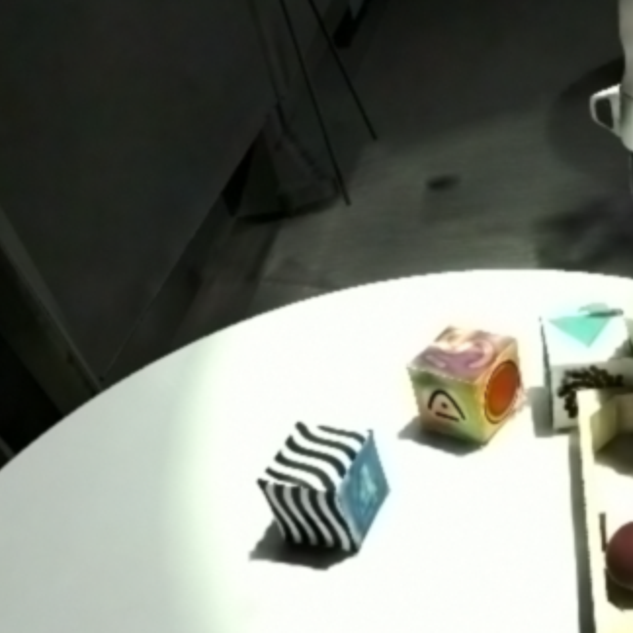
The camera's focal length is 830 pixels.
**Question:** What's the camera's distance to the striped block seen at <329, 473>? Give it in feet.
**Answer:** 2.3

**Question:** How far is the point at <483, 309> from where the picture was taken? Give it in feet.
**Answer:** 3.2

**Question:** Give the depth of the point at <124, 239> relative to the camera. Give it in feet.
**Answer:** 6.7

